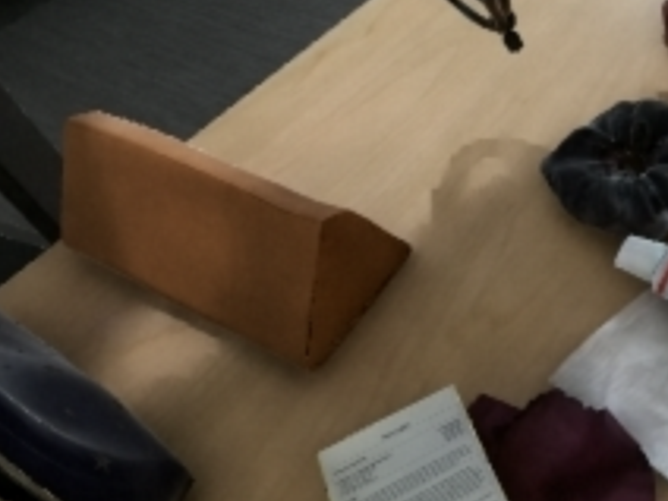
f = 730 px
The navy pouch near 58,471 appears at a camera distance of 10.3 inches.
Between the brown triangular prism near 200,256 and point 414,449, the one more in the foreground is point 414,449.
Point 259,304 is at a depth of 13.3 inches.
